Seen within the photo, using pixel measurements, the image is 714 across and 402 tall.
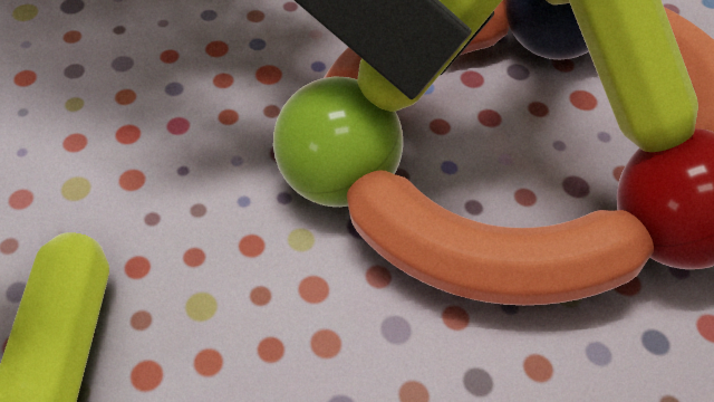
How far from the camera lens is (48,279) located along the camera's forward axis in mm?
226

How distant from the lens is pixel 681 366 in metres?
0.232

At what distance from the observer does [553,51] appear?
297 millimetres

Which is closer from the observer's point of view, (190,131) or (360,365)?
(360,365)

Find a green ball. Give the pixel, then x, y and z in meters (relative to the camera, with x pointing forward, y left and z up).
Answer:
(359, 142), at (0.243, -0.001, 0.015)

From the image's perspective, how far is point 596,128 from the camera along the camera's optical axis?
28.9 cm

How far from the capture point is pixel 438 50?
22.3cm

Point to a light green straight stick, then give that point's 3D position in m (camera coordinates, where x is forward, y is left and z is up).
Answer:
(44, 332), at (0.216, 0.070, -0.029)

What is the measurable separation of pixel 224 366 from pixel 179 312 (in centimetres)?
2.1

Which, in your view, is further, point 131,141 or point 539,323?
point 131,141

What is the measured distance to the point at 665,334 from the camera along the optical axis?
23.8cm

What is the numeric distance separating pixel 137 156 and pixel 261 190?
0.039 m

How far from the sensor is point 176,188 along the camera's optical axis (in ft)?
0.892

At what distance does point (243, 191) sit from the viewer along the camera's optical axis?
0.890 feet

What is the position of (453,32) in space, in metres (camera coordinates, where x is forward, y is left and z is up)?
(0.221, -0.022, 0.039)

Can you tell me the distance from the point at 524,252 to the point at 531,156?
0.061 metres

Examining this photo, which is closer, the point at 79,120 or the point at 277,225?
the point at 277,225

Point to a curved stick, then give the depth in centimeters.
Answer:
(508, 269), 22.6 centimeters

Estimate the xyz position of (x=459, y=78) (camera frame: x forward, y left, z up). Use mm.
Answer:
(305, -32, 39)

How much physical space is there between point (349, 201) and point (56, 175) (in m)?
0.090
